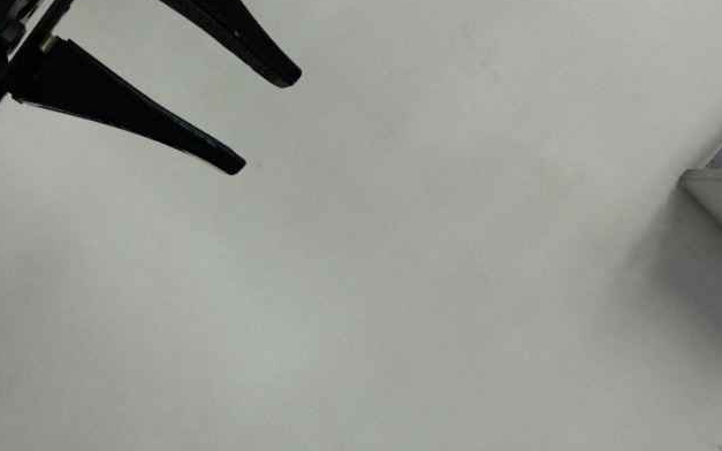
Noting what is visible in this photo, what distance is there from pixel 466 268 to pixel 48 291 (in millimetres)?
243

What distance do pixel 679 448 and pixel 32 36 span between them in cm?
46.0

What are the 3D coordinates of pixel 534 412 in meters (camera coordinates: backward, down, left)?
(-0.586, 0.112, -0.104)

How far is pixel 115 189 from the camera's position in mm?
551

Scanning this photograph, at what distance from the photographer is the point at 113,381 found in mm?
557

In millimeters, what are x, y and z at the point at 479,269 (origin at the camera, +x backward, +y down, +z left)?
(-578, 26, -70)

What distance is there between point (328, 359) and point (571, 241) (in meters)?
0.16

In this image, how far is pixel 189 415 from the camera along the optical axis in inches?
22.17

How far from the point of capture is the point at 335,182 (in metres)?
0.56

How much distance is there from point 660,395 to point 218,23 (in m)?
0.40

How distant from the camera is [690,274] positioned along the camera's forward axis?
593 mm

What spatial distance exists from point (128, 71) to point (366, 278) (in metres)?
0.18

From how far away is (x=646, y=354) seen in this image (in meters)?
0.59

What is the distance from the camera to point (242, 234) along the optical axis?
22.08 inches

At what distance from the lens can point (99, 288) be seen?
55.3 cm

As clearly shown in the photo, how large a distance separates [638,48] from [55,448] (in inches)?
16.30

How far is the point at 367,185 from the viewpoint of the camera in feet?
1.86

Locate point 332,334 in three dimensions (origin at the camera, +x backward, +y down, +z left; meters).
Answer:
(-0.570, 0.064, 0.017)
